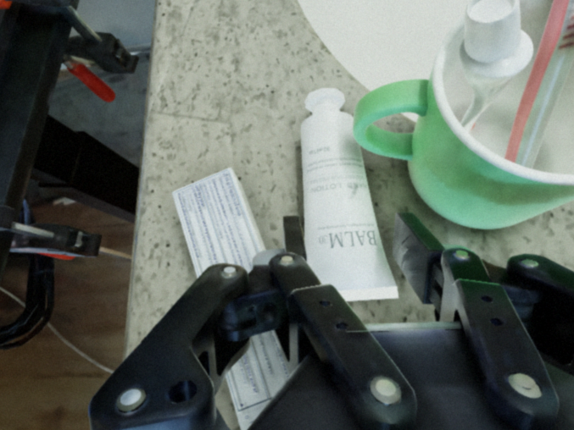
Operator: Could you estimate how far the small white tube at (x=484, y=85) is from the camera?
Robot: 13.5 cm
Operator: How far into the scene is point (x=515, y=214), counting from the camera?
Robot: 16.0 cm
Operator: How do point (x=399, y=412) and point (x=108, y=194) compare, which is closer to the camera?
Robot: point (x=399, y=412)
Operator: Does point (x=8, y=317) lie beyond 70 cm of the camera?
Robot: yes
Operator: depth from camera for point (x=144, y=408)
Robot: 7.5 cm
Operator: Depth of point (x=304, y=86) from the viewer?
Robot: 23.5 cm
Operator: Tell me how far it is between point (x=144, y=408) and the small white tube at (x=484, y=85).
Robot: 14.1 cm
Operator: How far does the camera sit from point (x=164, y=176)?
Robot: 23.4 cm
